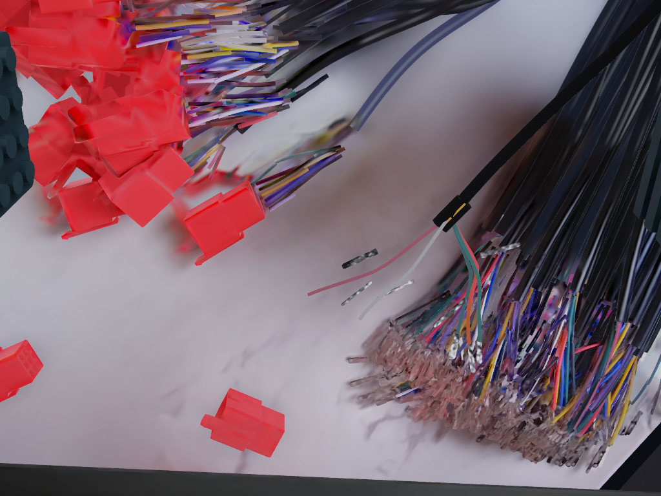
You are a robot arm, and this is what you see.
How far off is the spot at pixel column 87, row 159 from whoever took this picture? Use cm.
~26.7 cm
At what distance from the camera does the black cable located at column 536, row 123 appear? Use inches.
~10.5 in
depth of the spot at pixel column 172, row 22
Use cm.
~24.3 cm
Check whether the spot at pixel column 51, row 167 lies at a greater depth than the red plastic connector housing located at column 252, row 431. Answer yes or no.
no
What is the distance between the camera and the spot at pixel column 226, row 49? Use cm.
~25.8 cm
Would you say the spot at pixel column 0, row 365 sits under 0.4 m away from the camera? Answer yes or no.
yes
